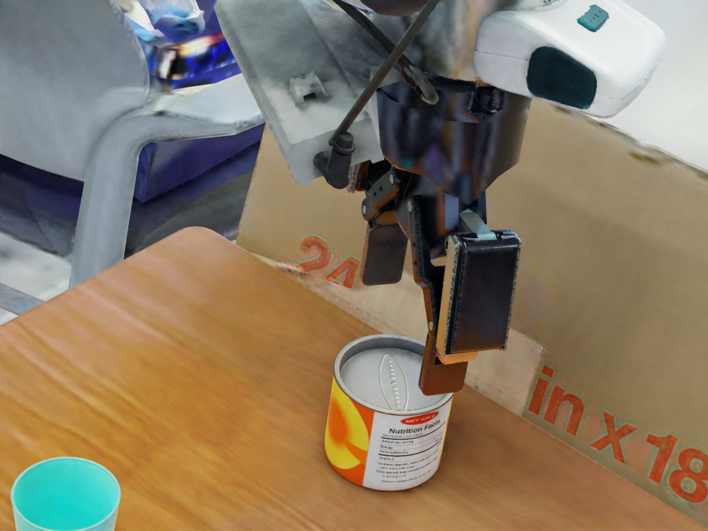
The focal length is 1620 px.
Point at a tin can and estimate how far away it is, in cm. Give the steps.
Position in the image: (397, 440)
Endpoints: (326, 428), (442, 448)
Apparent size = √((442 − 326)² + (448 − 428)²) = 118 px
Physical size ≈ 6.3 cm
Distance from the camera = focal length × physical size / apparent size = 1620 × 6.3 / 118 = 86.5 cm
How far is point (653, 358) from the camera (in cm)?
89.6
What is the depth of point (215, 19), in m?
1.794
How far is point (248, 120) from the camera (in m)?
1.336
